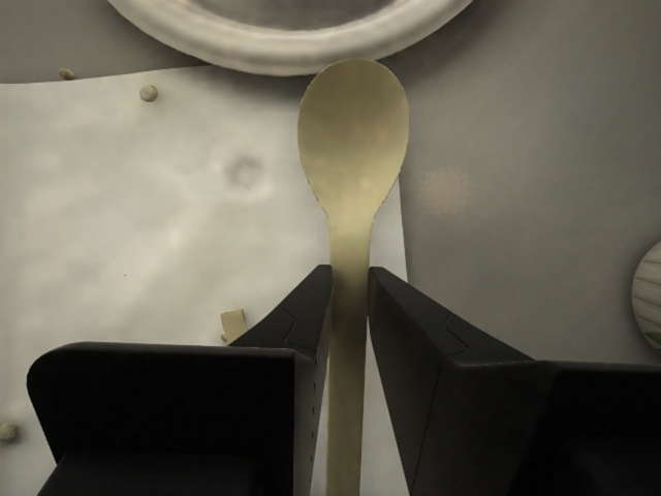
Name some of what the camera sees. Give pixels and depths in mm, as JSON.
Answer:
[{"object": "beige utensil", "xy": [333, 143], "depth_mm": 123}]

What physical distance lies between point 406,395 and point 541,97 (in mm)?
163

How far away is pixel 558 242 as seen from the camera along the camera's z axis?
6.68 inches

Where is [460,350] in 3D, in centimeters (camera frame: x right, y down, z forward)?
(2.2, 1.7, 6.3)

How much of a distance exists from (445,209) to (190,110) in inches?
4.91

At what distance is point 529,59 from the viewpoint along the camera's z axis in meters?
0.177

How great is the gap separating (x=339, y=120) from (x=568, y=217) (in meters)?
0.118

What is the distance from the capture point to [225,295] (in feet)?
0.514

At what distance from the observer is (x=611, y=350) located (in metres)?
0.167

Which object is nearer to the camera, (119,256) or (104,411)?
(104,411)

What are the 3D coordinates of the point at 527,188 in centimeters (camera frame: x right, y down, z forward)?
(8.8, -2.7, 17.1)

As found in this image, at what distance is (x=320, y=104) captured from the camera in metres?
0.120

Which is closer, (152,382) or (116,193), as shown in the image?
(152,382)

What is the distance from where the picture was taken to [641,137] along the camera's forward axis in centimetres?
17.7

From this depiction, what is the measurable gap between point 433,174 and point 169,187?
0.392 feet

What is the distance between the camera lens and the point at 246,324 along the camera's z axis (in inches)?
6.05

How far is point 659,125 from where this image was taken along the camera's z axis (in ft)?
0.583

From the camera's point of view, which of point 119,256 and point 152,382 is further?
point 119,256
